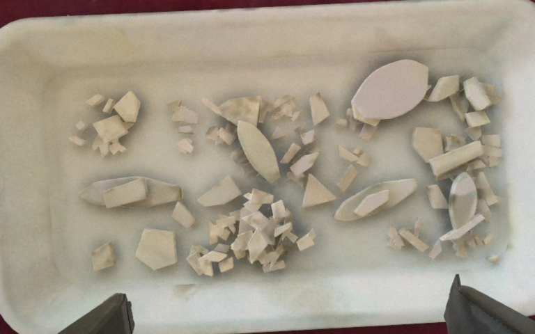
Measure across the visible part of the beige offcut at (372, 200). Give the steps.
Actual size ~ 2.1 cm
Opposite edges: (354, 212), (389, 190)
Size in the image = sqrt((389 - 354)**2 + (212 - 190)**2) = 41 px
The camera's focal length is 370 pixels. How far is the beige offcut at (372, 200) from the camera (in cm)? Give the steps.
Depth = focal length * actual size / size in the image = 370 * 2.1 / 41 = 19.0 cm
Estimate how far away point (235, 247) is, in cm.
18.1
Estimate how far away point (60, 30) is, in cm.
17.0
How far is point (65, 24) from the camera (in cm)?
17.0
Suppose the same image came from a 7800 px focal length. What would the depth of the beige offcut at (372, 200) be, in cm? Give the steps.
Depth = focal length * actual size / size in the image = 7800 * 2.1 / 41 = 399.5 cm
